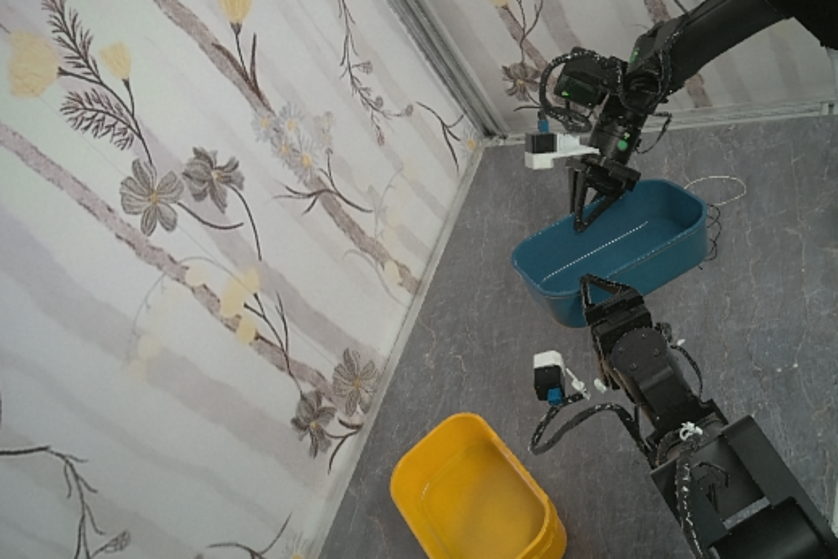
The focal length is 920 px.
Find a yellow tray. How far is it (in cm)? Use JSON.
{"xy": [467, 516], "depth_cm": 125.8}
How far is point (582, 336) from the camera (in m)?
1.39
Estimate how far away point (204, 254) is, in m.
1.28
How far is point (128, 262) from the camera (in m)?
1.17
